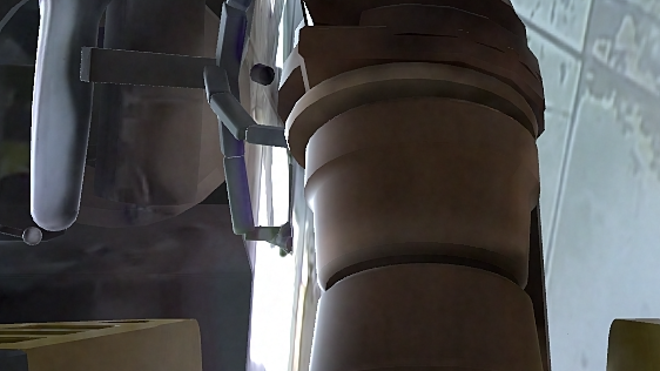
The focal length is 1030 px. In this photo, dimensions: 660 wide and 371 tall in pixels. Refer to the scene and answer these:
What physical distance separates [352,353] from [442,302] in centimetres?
1.3

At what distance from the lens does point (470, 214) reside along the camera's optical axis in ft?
0.44

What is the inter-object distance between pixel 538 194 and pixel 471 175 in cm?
1.7

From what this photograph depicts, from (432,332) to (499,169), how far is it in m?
0.03

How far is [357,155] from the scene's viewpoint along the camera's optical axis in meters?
0.14

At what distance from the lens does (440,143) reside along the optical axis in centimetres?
13.5

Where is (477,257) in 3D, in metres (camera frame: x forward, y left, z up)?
(0.133, -0.019, -0.009)

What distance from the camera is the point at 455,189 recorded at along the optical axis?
0.441 feet

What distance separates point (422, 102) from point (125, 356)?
55 millimetres

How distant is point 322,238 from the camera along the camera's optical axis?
142 mm

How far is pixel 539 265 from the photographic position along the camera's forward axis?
0.32 m

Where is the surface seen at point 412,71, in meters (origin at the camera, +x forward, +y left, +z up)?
(0.138, -0.011, 0.015)

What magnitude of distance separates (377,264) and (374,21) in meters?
0.03

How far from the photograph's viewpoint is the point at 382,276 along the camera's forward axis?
13.0cm

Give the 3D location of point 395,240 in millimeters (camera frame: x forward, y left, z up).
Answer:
(133, -8, -7)

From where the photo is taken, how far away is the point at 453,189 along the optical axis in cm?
13.5

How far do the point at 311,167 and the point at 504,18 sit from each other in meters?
0.04

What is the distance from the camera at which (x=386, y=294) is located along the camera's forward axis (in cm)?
12.9
